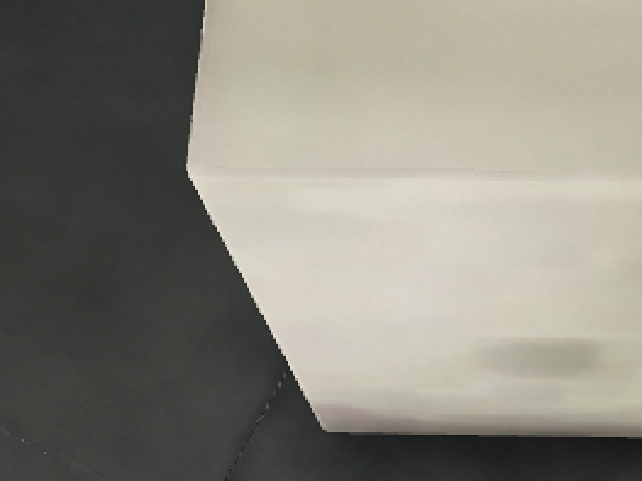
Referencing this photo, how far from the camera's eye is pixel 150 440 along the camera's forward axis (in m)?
0.176

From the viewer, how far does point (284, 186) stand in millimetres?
103

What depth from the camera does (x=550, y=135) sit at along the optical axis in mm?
101

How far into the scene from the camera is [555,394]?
15.3 centimetres

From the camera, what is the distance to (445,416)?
164 mm

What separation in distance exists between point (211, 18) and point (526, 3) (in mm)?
21

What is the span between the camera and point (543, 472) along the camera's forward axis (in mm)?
171

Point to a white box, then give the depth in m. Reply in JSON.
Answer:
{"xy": [616, 72], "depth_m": 0.102}

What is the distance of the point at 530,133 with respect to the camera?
101 mm

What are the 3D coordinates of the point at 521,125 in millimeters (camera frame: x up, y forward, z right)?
(7, 102, 13)

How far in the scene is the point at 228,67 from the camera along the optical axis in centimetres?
10.5

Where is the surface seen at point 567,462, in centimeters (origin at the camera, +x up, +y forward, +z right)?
(-2.3, 17.1, 2.6)
